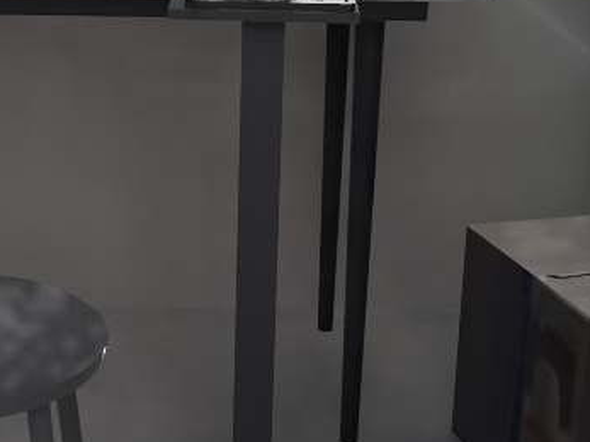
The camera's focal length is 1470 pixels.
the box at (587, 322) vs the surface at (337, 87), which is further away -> the surface at (337, 87)
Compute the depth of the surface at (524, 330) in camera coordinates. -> 6.8 ft
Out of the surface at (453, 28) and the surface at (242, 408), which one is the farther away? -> the surface at (453, 28)
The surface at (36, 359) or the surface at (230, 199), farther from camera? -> the surface at (230, 199)
